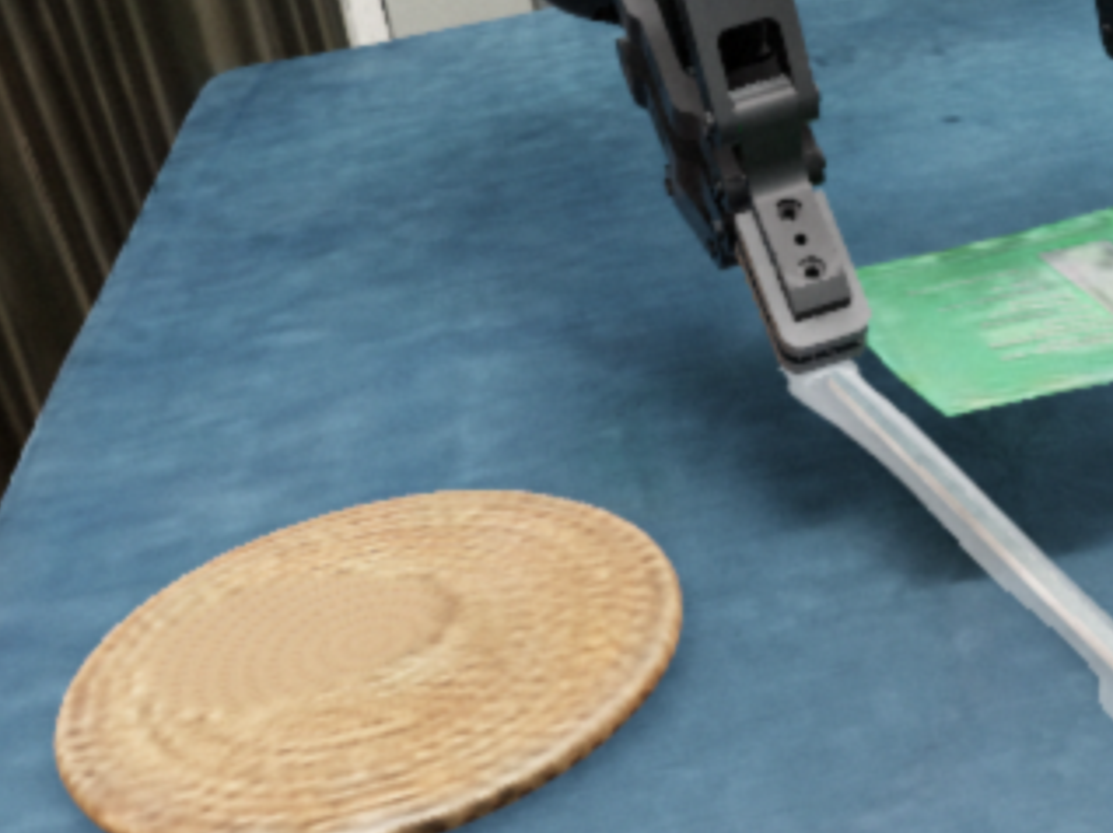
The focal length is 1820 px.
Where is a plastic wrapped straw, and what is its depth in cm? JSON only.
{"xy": [967, 512], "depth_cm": 46.1}
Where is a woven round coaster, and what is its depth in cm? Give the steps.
Pixel: (180, 719)
Edges: (63, 781), (674, 577)
Span in the image = sqrt((674 - 63)^2 + (781 - 577)^2) = 644 px
Actual span: about 15.3 cm
Depth = focal length * actual span / span in the image = 1820 * 15.3 / 644 = 43.2 cm
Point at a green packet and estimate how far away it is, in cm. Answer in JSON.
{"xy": [932, 334], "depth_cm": 43.0}
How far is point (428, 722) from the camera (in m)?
0.419
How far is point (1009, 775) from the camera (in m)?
0.380
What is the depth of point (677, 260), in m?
0.652
